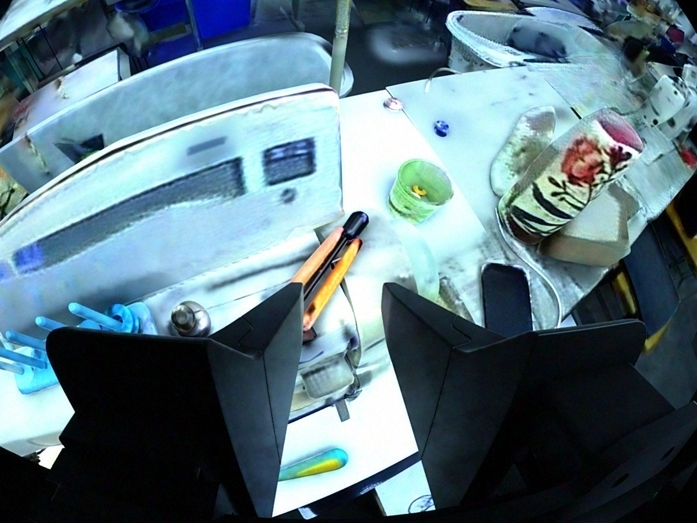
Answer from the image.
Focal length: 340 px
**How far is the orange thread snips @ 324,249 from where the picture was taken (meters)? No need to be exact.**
Approx. 0.20 m.

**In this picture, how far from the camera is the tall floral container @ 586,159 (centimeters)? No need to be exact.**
Approx. 30 cm.

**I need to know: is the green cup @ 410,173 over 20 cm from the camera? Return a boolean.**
True

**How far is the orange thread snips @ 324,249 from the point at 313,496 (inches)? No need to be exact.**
Approx. 12 in.

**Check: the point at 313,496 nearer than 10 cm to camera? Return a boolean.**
False

